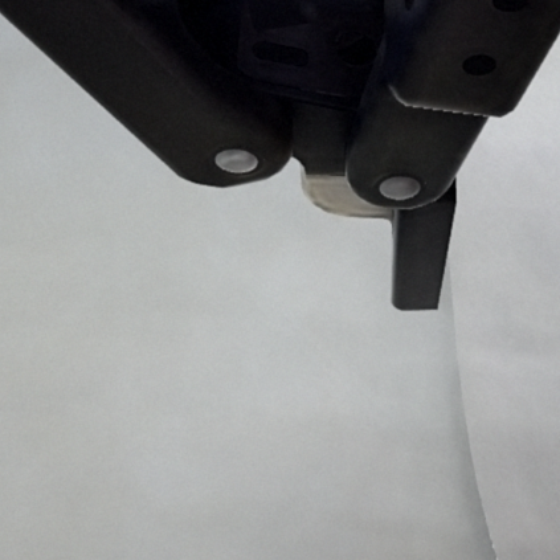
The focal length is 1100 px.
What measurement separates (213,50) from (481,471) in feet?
0.315

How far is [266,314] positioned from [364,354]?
0.072 feet

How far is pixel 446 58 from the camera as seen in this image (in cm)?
9.7

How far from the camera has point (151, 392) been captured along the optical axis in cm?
20.6

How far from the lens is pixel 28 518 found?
18.8 centimetres

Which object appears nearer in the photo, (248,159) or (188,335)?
(248,159)

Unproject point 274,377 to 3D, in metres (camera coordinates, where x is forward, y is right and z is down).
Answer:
(0.207, -0.001, 0.018)

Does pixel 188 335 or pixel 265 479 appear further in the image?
pixel 188 335

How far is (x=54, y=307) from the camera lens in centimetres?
22.2

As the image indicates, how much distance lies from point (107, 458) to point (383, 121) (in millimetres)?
103

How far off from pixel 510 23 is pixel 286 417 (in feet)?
0.391

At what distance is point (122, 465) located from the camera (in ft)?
0.638

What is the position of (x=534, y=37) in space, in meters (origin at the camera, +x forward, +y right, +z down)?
(0.093, 0.022, -0.021)

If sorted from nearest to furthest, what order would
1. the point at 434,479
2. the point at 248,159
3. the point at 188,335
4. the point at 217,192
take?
the point at 248,159
the point at 434,479
the point at 188,335
the point at 217,192

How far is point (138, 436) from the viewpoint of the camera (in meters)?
0.199

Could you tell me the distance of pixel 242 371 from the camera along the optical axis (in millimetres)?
208

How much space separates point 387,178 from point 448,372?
8.9 cm

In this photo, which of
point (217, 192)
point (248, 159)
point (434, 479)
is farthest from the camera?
point (217, 192)

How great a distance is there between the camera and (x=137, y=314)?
220 millimetres

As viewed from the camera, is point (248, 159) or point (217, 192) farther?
point (217, 192)

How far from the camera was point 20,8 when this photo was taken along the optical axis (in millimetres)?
99

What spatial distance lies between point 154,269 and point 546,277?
0.080 m

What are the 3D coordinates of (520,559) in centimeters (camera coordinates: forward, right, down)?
(17.3, 3.9, 4.5)
